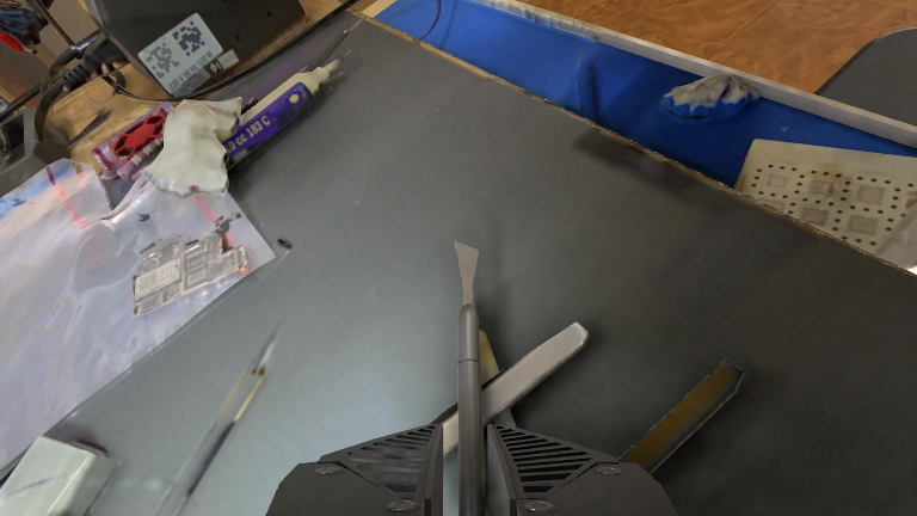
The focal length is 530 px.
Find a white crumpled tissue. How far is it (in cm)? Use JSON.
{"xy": [190, 166], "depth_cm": 28.8}
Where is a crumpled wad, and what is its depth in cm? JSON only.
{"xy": [706, 105], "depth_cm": 32.0}
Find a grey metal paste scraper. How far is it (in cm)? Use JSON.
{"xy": [474, 436], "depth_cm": 15.8}
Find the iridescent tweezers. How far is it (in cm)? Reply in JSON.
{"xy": [711, 389], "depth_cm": 14.7}
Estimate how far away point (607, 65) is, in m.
0.391
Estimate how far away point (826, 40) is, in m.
1.195
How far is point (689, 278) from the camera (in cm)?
18.5
